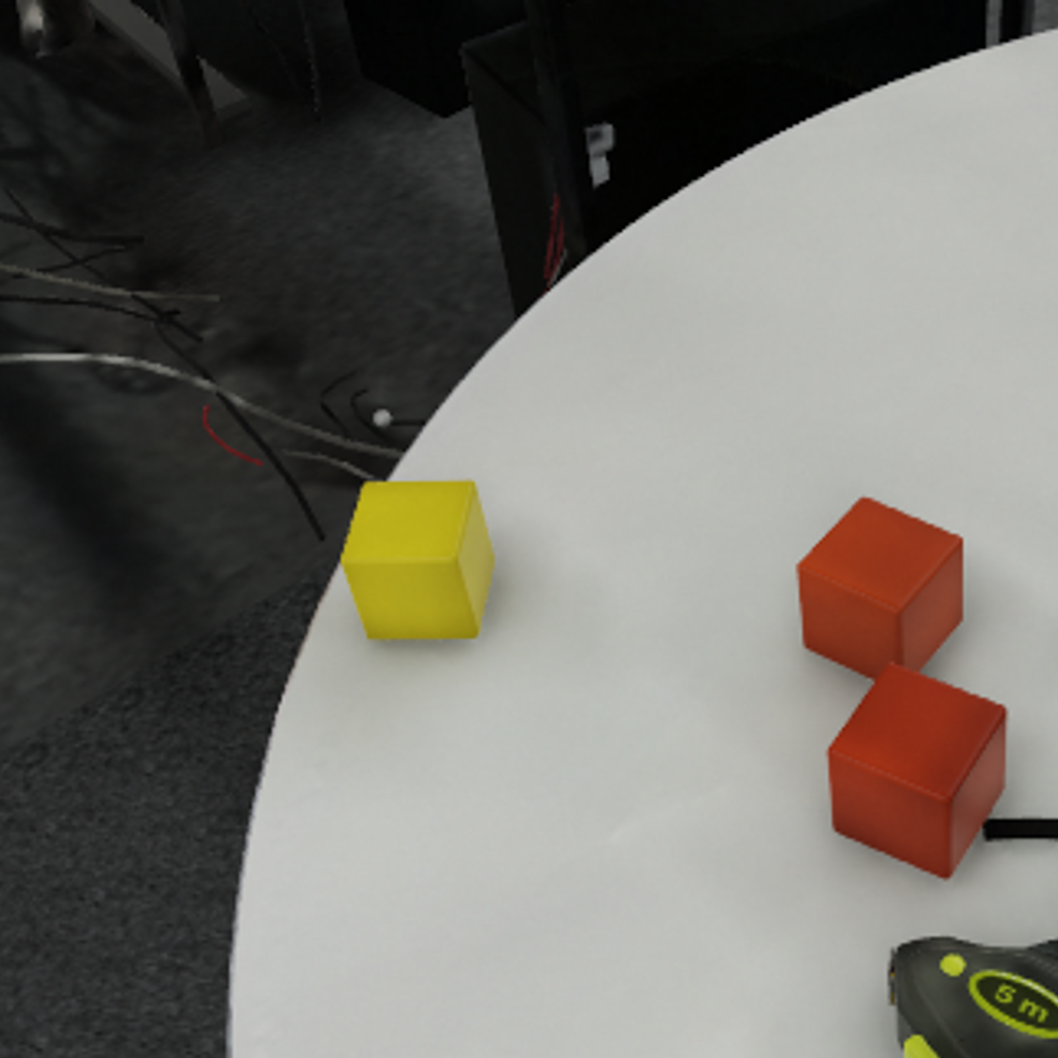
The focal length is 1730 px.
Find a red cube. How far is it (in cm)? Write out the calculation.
Position in the image: (941, 777)
Edges: (880, 850), (952, 685)
Apparent size = sqrt((952 - 880)**2 + (850 - 685)**2) = 180 px
True size ~ 6.8 cm
Distance = focal length * true size / apparent size = 1730 * 6.8 / 180 = 65.4 cm
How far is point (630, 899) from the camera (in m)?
0.65
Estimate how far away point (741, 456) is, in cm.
81.4
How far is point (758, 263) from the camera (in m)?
0.92
